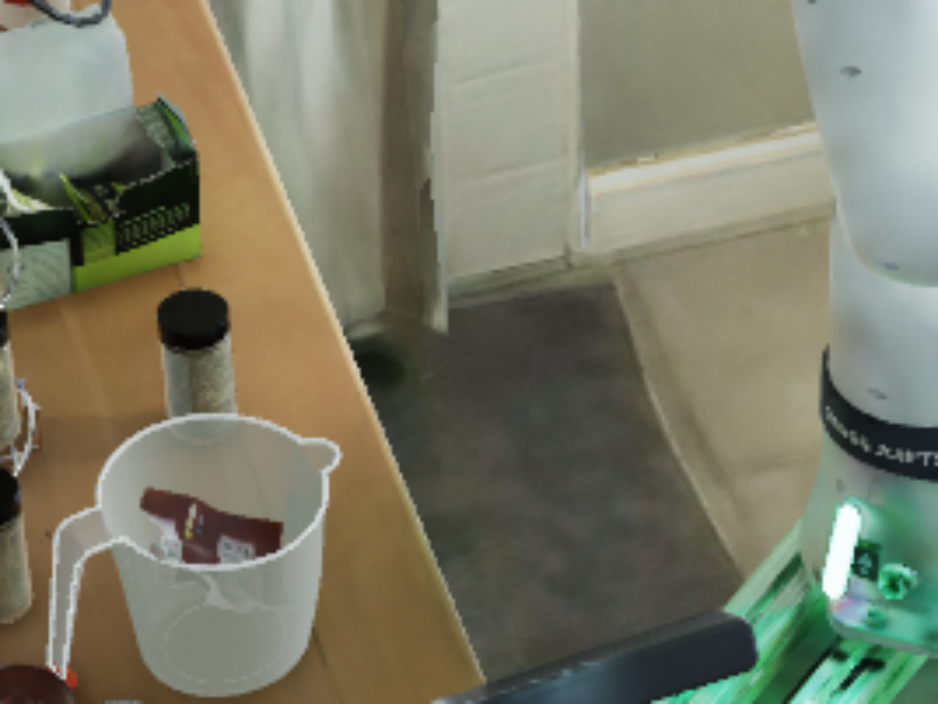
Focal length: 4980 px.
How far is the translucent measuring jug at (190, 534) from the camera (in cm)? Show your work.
True span ≈ 15.9 cm
Edge pixels: (171, 686), (207, 413)
Span in pixels = √((207 − 171)² + (686 − 413)²) = 275 px
Distance from the camera = focal length × true span ÷ span in pixels = 4980 × 15.9 ÷ 275 = 287.9 cm
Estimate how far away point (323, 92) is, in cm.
419.8
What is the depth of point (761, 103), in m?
4.512
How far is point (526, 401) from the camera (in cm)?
439.8
